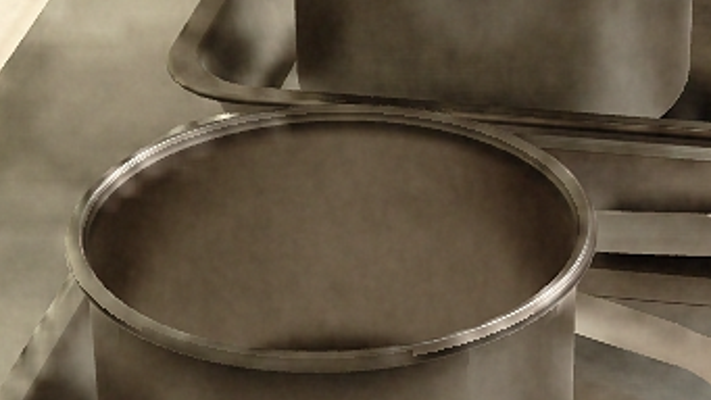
1. Could you estimate how far the steel pot seen at (434, 323) is from the camera?
1.34 m
2. I need to know which is nearer the camera, the surface at (238, 19) or the surface at (105, 186).
the surface at (105, 186)
3. How far from the steel pot seen at (434, 323) is the surface at (238, 19)?
0.23 m
4. Tell me how far into the scene the surface at (486, 86) sits, measured from the camera.
1.45 m
5. Which object lies further away from the lens, the surface at (322, 255) or the surface at (80, 84)?
the surface at (80, 84)
6. Please tell me the depth of the surface at (518, 26) as seen from the camera.
1.43 m
7. Measure how far the surface at (486, 86) and the surface at (126, 198) are from each other.
0.22 m
8. How far is the surface at (126, 198) from where the picture was taken?
1.28 m
